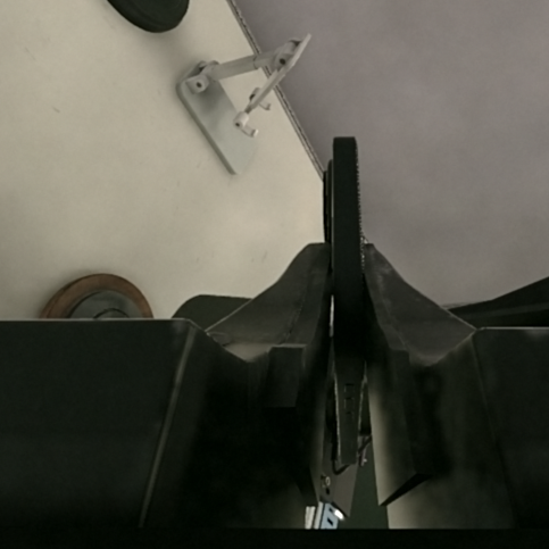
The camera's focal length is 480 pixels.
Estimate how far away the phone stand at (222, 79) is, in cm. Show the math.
Real size ≈ 9.0 cm
Edge pixels: (193, 65), (273, 105)
Size in the image = √((273 - 193)² + (105 - 65)²) = 89 px
Distance = focal length · real size / size in the image = 480 · 9.0 / 89 = 48.5 cm
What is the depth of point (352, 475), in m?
0.622
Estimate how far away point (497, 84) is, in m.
0.608
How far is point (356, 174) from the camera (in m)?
0.136
